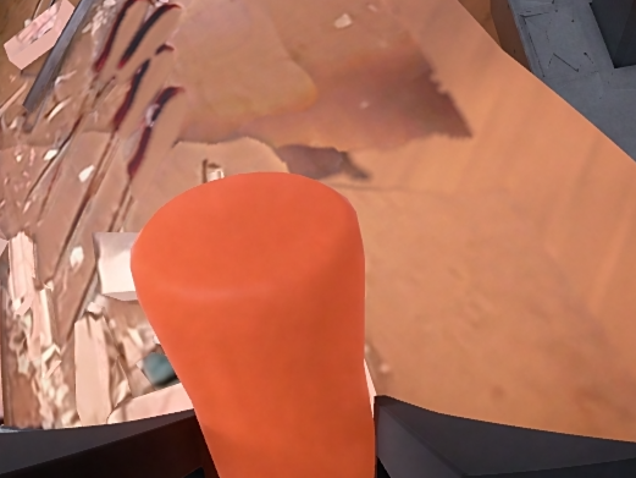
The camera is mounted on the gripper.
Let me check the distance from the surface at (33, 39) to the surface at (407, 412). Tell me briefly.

It's about 36.0 cm.

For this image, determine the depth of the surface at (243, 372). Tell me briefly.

Looks like 7.6 cm.

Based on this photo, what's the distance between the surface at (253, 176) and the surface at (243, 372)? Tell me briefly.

I get 3.2 cm.

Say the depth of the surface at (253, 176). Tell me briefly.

About 9.3 cm from the camera.

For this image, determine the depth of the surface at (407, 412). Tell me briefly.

It's roughly 8.1 cm from the lens.

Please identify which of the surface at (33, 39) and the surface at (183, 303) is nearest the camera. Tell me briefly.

The surface at (183, 303) is closer.

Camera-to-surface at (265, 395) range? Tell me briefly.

I'd estimate 7.9 cm.

